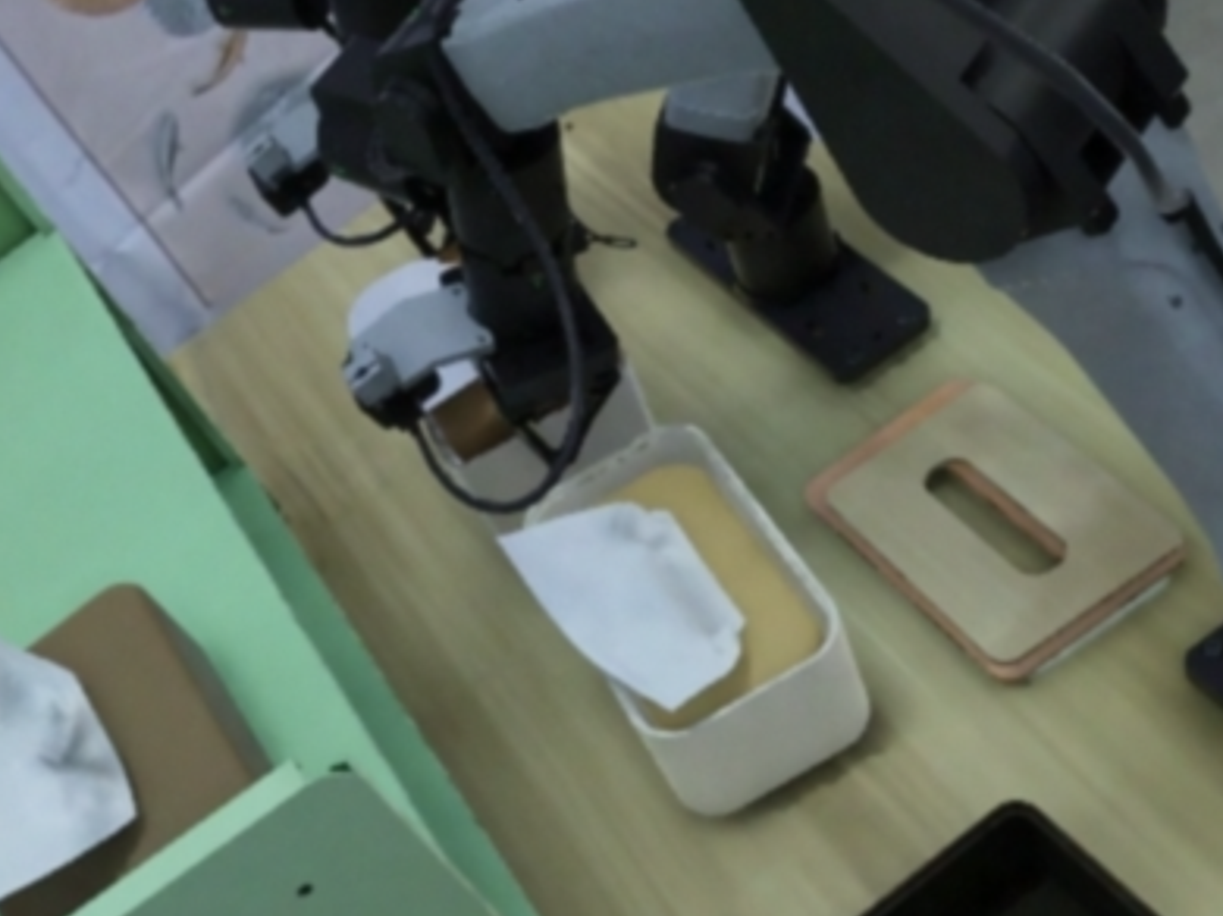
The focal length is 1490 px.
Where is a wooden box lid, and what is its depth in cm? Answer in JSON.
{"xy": [1064, 506], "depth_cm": 77.7}
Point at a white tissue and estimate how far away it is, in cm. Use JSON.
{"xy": [647, 588], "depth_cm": 74.7}
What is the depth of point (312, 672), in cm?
56.7
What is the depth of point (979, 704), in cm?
75.3
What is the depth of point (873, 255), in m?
0.941
